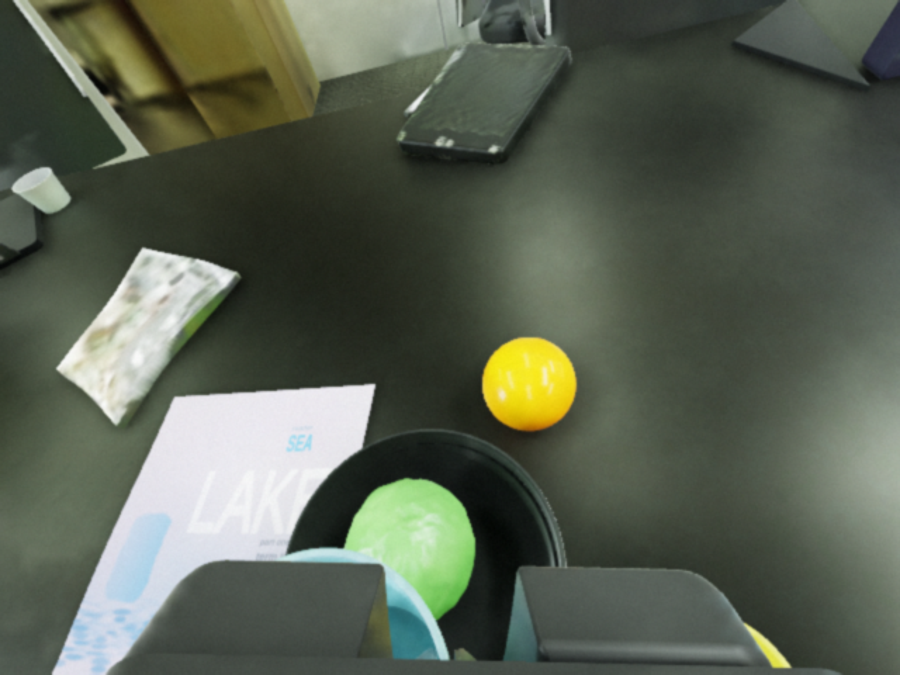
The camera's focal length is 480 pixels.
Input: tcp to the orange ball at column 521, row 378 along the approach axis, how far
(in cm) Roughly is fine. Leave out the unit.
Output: 24
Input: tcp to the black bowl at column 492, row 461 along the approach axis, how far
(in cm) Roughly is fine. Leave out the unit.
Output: 17
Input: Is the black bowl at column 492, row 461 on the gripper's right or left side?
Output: right
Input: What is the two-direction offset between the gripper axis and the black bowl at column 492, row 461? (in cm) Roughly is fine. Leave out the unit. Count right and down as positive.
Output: 3, 4
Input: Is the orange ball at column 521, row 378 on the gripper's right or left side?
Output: right
